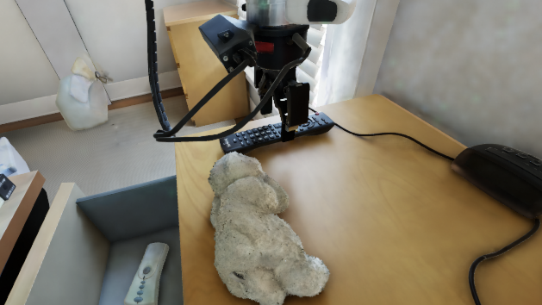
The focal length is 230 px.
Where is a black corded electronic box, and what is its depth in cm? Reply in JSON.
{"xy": [495, 166], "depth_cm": 30.5}
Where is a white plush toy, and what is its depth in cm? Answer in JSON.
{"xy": [239, 182], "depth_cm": 28.4}
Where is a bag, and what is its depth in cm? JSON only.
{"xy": [77, 85], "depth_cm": 184.0}
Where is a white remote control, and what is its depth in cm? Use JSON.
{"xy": [147, 277], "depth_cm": 46.8}
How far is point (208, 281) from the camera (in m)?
0.263
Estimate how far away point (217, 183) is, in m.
0.301
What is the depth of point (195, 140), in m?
0.211
